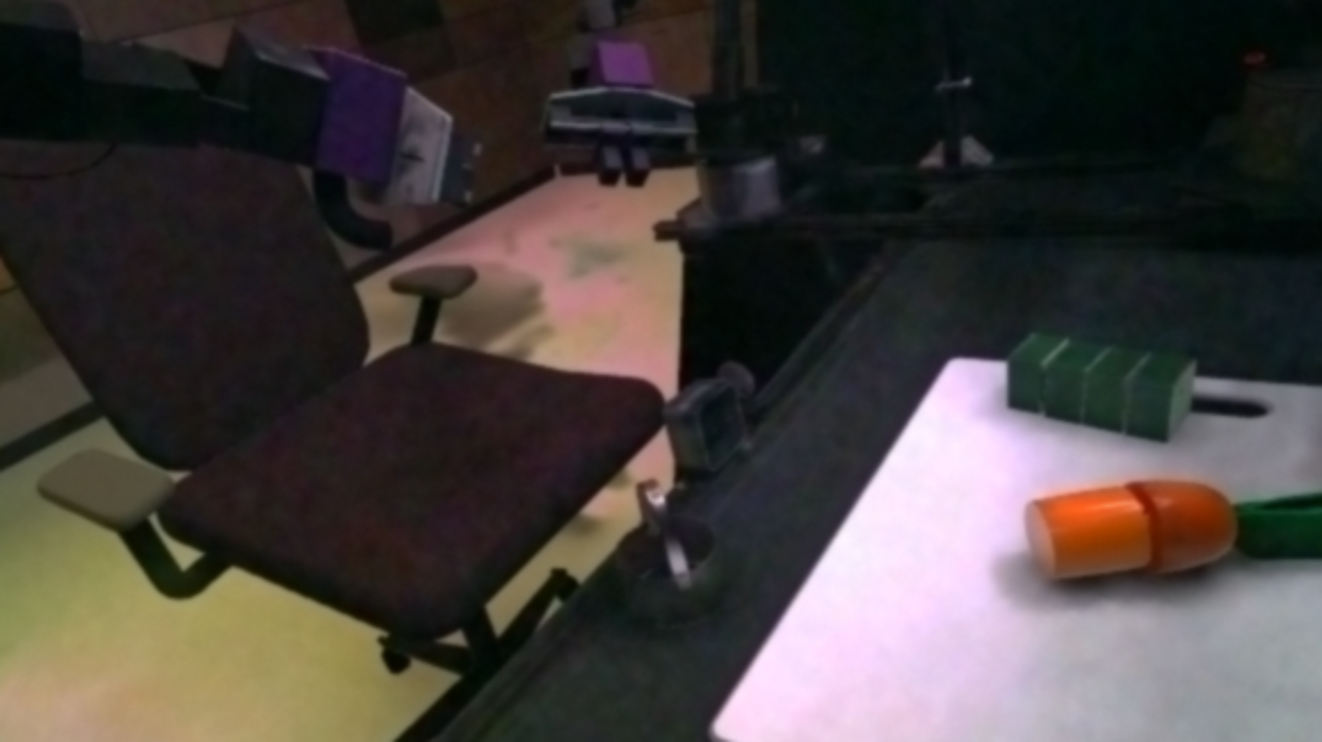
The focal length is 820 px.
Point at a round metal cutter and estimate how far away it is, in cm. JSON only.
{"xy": [686, 587], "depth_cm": 41.6}
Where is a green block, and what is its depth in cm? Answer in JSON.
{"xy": [1062, 377], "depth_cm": 48.0}
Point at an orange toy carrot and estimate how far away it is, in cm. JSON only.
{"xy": [1186, 528], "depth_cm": 35.4}
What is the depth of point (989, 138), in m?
0.917
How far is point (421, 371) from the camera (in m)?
1.263
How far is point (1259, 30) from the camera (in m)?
0.763
